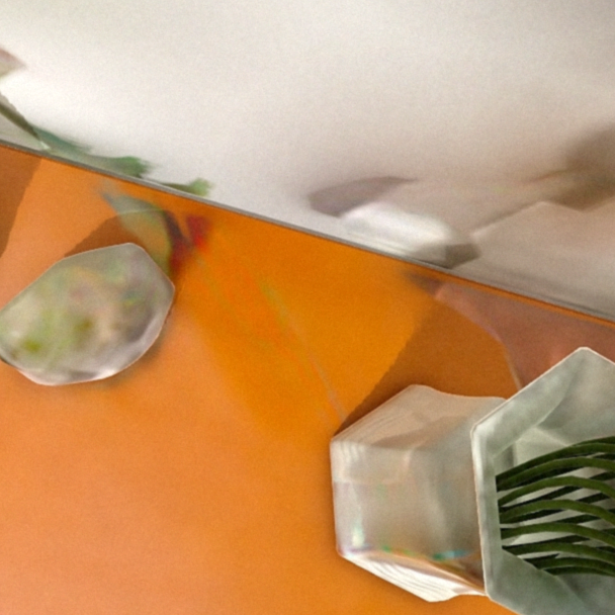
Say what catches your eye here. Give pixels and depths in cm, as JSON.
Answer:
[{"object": "small bag", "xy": [40, 334], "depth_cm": 31.0}]

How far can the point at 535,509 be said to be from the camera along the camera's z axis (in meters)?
0.234

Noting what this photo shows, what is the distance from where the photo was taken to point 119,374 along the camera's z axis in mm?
367

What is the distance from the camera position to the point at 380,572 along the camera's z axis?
358 millimetres

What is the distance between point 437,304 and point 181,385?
0.157 metres

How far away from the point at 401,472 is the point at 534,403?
8.8 cm

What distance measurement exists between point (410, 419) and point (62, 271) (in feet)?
0.585

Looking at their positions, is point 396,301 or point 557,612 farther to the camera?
point 396,301

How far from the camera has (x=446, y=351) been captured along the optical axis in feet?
1.348

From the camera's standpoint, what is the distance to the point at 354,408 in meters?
0.391

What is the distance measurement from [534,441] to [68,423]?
0.764 ft

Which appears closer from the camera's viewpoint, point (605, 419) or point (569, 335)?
point (605, 419)

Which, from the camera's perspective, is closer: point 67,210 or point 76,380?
point 76,380

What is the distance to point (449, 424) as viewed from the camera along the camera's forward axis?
0.303 metres

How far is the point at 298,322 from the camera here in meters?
0.395

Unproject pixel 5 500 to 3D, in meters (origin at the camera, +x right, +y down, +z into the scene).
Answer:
(-0.148, 0.094, 0.341)

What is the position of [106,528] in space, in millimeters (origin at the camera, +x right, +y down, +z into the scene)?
(-101, 111, 348)

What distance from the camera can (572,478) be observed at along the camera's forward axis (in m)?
0.216
